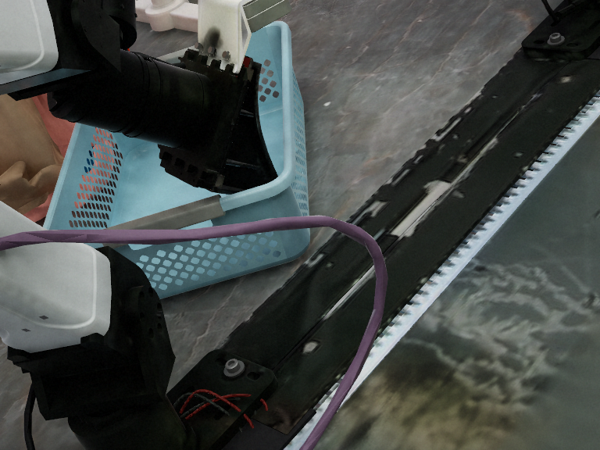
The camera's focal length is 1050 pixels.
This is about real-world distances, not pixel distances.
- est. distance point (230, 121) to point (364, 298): 163 mm
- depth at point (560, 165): 826 mm
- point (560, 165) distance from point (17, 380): 469 mm
